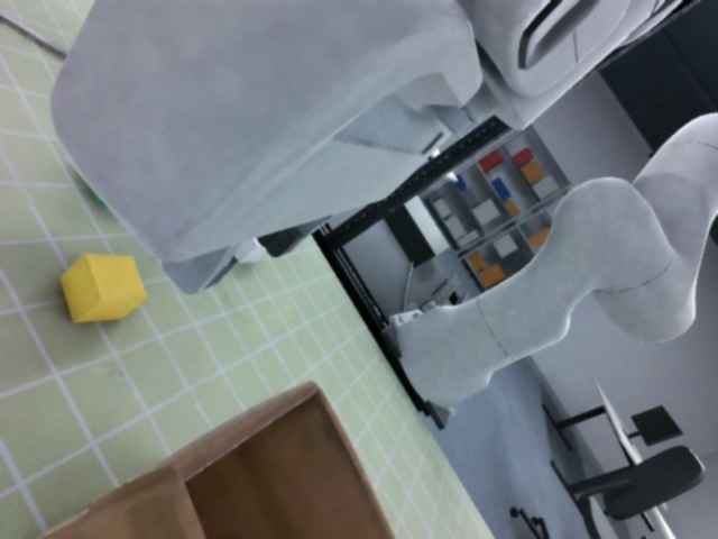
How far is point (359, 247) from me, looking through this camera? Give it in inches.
~33.7 in.
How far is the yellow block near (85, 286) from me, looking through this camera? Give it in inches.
~10.5 in.
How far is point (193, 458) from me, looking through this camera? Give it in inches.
~5.8 in.
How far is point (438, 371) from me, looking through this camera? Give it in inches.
~23.9 in.
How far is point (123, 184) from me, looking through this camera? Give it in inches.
~2.9 in.
